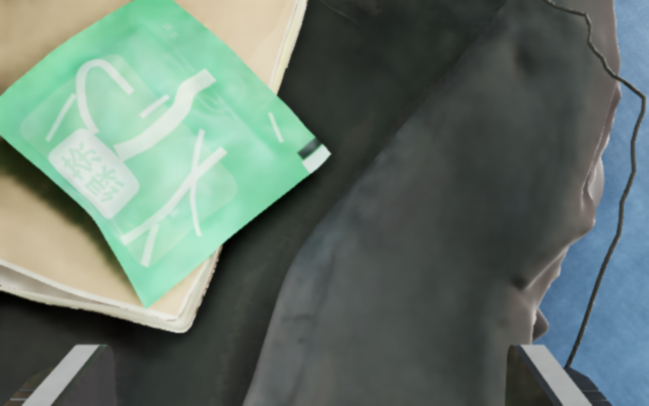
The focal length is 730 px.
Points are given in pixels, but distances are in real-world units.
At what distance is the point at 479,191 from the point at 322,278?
0.193ft

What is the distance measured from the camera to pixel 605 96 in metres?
0.229

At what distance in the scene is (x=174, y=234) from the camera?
256 millimetres

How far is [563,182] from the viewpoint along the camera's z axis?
0.741 feet

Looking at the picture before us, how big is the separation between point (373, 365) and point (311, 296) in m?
0.031

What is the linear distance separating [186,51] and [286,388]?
13.2cm

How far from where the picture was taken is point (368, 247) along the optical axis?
243mm

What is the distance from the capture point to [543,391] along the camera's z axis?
132 millimetres

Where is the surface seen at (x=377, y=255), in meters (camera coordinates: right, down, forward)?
(0.018, 0.018, 0.244)

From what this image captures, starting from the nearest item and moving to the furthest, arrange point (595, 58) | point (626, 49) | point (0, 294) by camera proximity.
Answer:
point (595, 58) < point (0, 294) < point (626, 49)

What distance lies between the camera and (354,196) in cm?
24.8

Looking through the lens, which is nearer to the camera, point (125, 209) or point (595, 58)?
point (595, 58)

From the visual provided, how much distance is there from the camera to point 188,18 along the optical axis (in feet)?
0.927

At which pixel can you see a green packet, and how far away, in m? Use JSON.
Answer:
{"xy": [204, 163], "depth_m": 0.263}

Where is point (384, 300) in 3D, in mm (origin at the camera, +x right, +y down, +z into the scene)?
(20, 33, 242)

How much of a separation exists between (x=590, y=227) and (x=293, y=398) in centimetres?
10.9

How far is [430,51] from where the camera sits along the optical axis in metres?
0.283

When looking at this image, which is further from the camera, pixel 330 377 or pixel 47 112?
pixel 47 112
